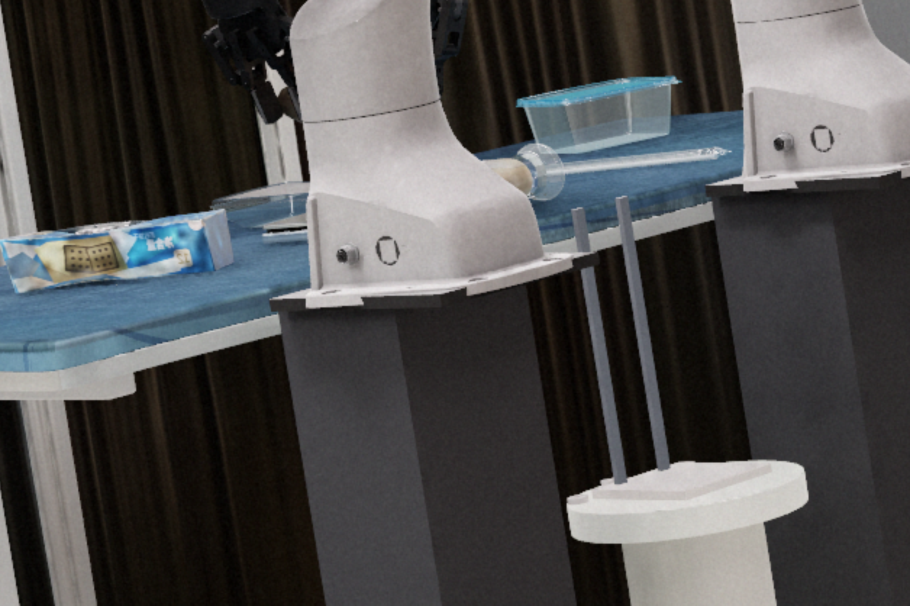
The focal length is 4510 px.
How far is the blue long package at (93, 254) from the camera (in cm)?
411.1
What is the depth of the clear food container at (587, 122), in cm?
451.0
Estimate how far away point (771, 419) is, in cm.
391.2
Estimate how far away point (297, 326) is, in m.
3.57
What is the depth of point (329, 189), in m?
3.53
